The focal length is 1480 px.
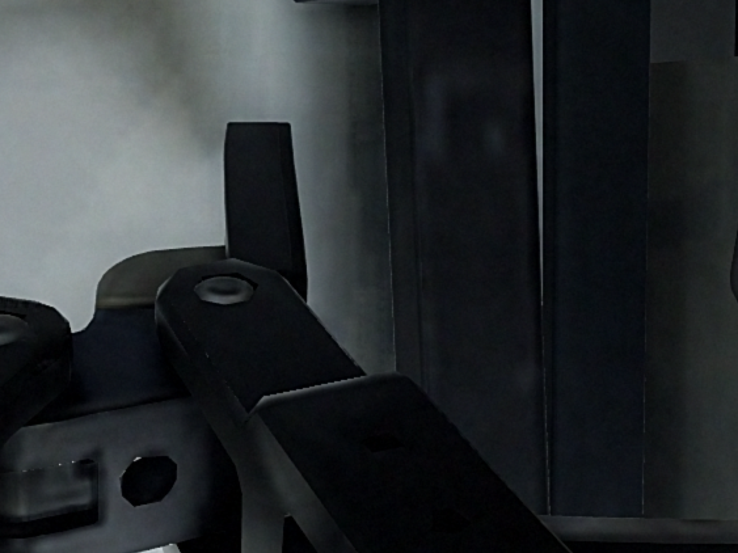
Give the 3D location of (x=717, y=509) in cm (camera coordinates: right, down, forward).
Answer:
(5.3, 3.6, 23.1)

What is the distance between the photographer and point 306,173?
19.1 centimetres

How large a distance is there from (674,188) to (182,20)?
9.1cm

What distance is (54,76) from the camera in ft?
0.57

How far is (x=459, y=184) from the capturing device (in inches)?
6.70

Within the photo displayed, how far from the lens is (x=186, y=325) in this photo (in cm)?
11.7

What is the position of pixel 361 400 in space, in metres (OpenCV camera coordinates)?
(-0.001, 0.008, 0.102)

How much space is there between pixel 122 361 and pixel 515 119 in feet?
0.22

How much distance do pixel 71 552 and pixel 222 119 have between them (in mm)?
77

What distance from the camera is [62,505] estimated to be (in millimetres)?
121

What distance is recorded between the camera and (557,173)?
207mm

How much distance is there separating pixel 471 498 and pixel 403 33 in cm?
8.6

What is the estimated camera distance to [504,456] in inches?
6.90

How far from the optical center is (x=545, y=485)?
0.18m

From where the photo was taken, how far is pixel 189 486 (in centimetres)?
12.4

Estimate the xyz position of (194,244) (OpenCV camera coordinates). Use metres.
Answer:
(-0.022, -0.004, 0.185)

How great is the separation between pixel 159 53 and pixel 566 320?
0.07m
